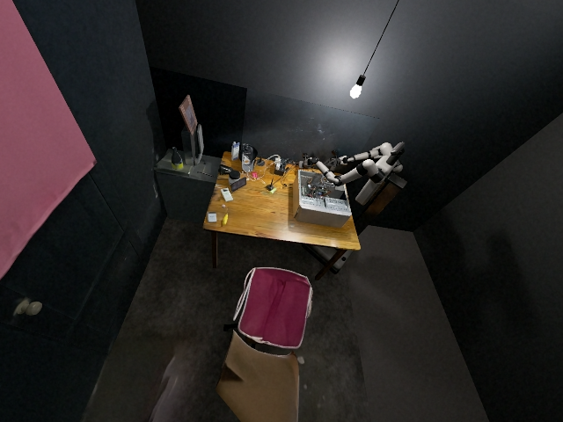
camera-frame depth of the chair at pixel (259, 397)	0.98 metres.
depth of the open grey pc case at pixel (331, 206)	1.79 metres.
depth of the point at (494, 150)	2.12 metres.
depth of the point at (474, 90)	1.71 metres.
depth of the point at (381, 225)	3.08 metres.
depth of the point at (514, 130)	1.96 metres.
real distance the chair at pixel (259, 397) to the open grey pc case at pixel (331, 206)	1.27 metres.
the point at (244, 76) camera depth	1.65 metres.
